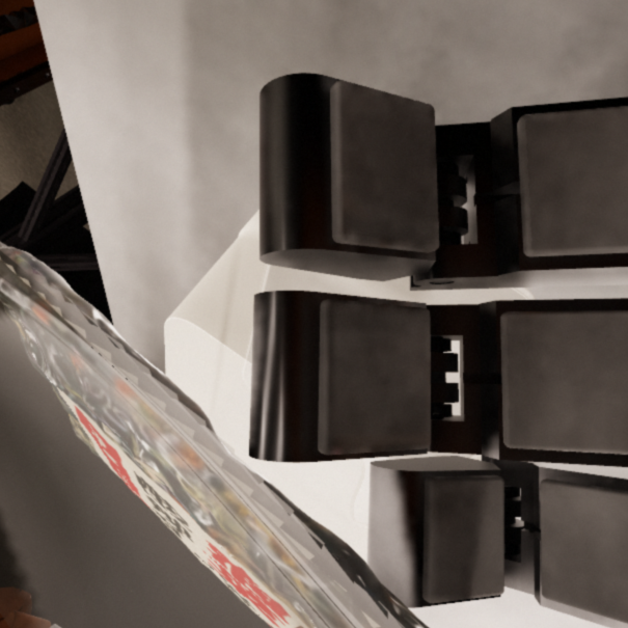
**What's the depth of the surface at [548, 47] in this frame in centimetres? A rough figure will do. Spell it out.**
Fifteen centimetres

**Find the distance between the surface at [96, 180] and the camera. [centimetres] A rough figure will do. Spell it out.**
Thirty-four centimetres

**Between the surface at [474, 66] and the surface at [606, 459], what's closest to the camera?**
The surface at [606, 459]

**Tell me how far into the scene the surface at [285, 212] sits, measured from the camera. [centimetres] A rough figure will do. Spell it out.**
Eight centimetres

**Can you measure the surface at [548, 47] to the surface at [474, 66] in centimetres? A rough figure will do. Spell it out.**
Two centimetres

